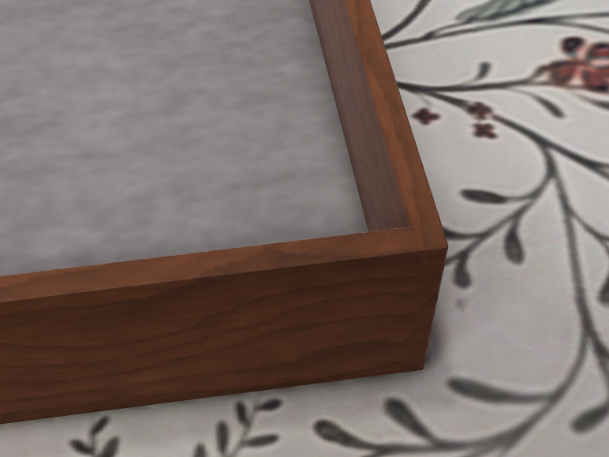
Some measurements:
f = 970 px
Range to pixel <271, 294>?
Estimated at 12.3cm.
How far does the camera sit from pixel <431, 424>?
That's 14.0cm.
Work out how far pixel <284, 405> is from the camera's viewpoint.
It's 14.2cm away.
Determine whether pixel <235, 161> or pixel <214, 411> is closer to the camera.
Pixel <214, 411>, by the look of it.
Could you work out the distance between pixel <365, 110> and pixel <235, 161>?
~2.9cm
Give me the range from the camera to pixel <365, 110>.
That's 14.5cm.
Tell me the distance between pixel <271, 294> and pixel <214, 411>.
About 2.7cm, straight-line.
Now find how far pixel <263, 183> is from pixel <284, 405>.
Estimated: 3.9cm.
